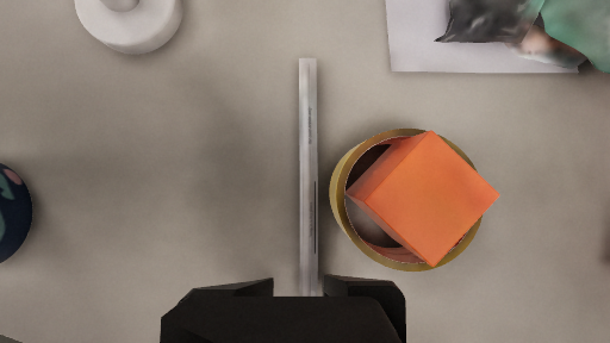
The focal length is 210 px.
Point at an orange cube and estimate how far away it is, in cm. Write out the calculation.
Pixel: (424, 181)
Edges: (386, 233), (459, 156)
Span in the image = sqrt((459 - 386)^2 + (233 - 156)^2) = 106 px
Real span ≈ 5.8 cm
Distance from the camera = focal length * real span / span in the image = 210 * 5.8 / 106 = 11.5 cm
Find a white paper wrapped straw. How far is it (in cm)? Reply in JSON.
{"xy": [311, 122], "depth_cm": 15.1}
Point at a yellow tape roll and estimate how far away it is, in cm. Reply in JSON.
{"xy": [409, 259], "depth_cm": 13.2}
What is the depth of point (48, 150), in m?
0.159
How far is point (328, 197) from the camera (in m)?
0.157
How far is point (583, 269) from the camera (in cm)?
15.5
